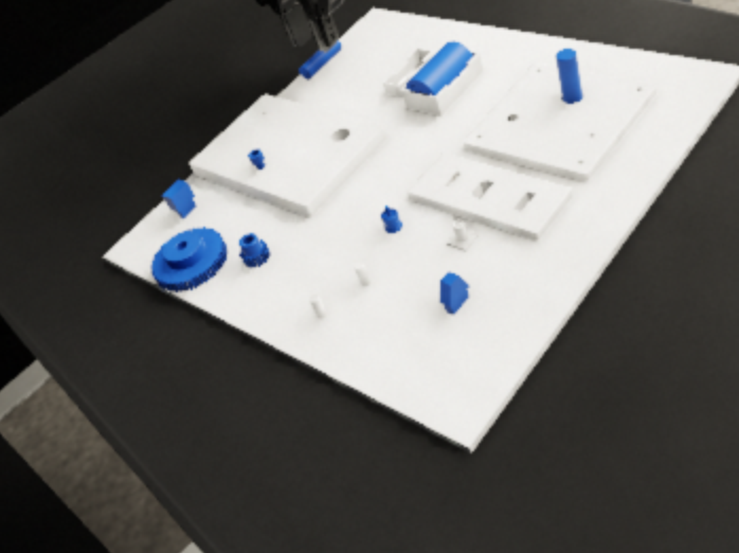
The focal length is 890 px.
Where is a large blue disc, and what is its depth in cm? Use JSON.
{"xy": [191, 253], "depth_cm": 69.1}
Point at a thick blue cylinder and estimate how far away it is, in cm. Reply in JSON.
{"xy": [430, 79], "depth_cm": 74.3}
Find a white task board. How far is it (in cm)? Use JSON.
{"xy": [553, 174], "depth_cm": 66.1}
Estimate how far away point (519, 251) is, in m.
0.617
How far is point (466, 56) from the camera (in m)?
0.762
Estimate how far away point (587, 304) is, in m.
0.575
